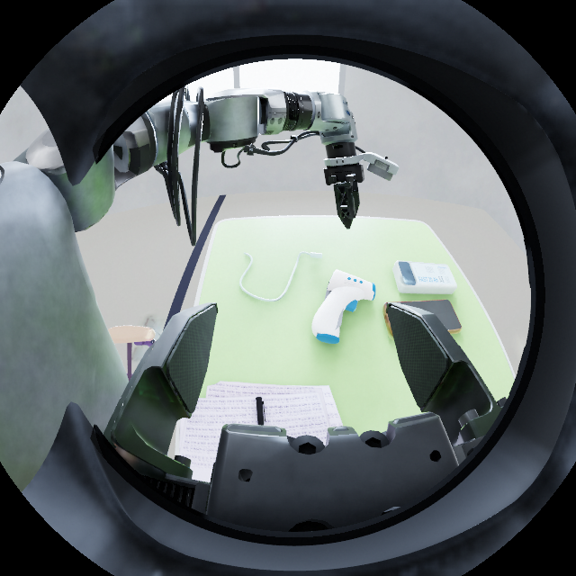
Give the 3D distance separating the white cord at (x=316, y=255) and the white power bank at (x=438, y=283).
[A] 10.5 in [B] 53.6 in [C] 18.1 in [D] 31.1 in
[A]
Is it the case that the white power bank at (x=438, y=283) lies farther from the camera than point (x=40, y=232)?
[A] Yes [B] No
[A]
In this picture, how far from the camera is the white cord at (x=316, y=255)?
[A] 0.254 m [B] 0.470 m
[B]
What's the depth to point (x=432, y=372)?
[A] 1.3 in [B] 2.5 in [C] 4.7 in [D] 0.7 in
[B]
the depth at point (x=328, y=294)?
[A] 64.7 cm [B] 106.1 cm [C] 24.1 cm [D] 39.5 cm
[D]
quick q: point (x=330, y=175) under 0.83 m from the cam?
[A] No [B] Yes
[B]
